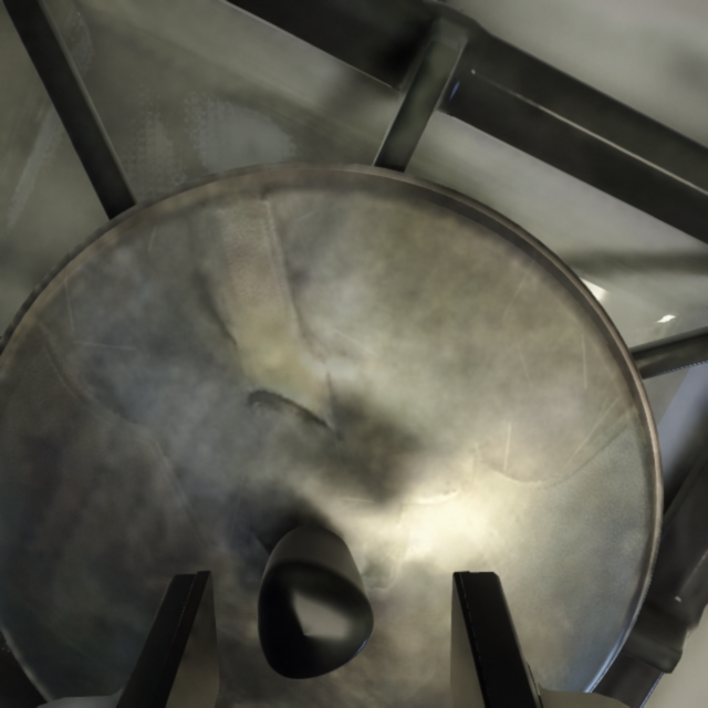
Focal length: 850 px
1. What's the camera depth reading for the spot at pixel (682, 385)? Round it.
25 cm
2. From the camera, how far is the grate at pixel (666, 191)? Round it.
21 cm
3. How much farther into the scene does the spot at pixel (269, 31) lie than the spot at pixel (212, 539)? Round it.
4 cm
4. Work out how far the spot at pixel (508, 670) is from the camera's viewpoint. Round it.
11 cm
